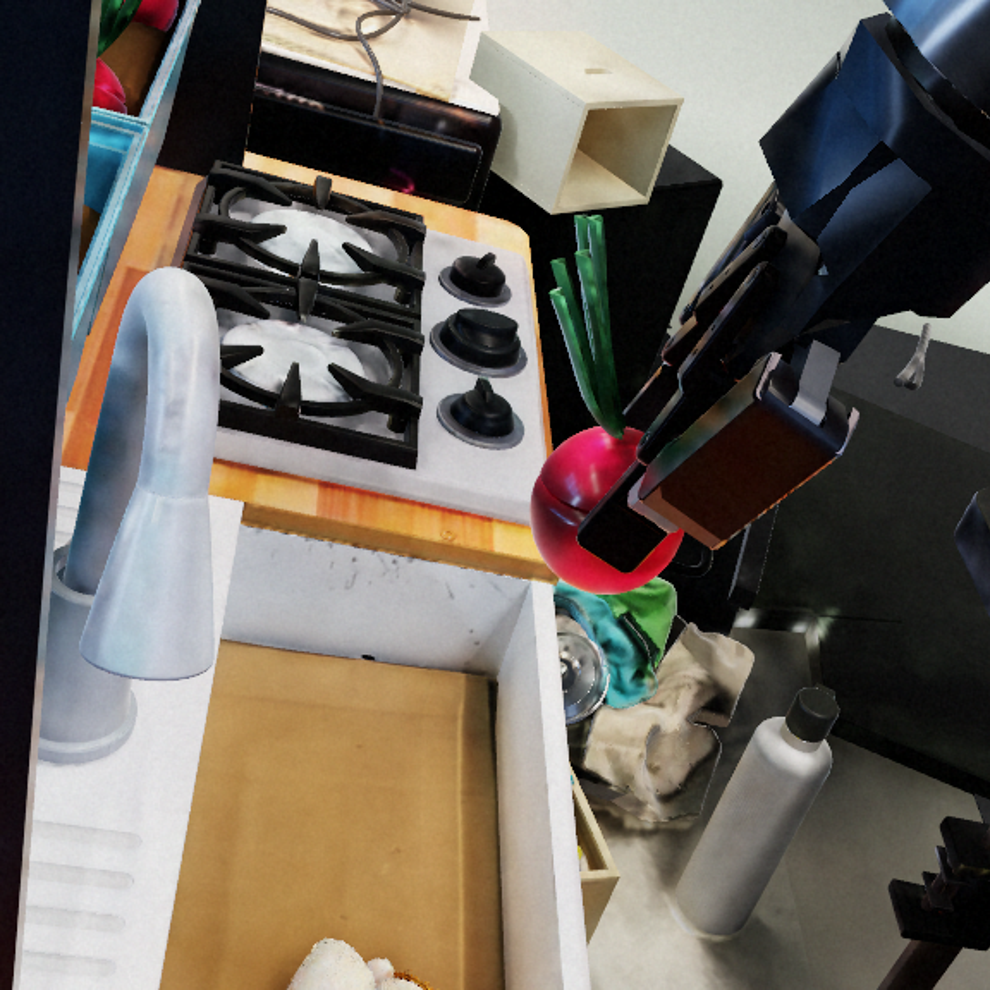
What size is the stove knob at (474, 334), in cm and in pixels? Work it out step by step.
True size ≈ 4.7 cm
Edges: (443, 324), (520, 350)
Apparent size = √((520 - 443)² + (350 - 324)²) = 81 px
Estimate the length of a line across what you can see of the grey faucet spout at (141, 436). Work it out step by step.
True size ≈ 11.9 cm
Edges: (137, 678), (145, 276)
Apparent size = √((145 - 137)² + (678 - 276)²) = 402 px
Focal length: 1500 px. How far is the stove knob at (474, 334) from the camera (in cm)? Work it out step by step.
Distance from the camera = focal length × true size / apparent size = 1500 × 4.7 / 81 = 87.0 cm
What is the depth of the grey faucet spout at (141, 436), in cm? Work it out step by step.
Distance from the camera = focal length × true size / apparent size = 1500 × 11.9 / 402 = 44.4 cm
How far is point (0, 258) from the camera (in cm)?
28.2
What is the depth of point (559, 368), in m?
1.544
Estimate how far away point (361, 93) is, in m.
1.295
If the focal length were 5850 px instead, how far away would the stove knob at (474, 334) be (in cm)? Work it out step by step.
Distance from the camera = focal length × true size / apparent size = 5850 × 4.7 / 81 = 339.4 cm
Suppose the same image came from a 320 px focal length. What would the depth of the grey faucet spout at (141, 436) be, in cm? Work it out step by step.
Distance from the camera = focal length × true size / apparent size = 320 × 11.9 / 402 = 9.5 cm
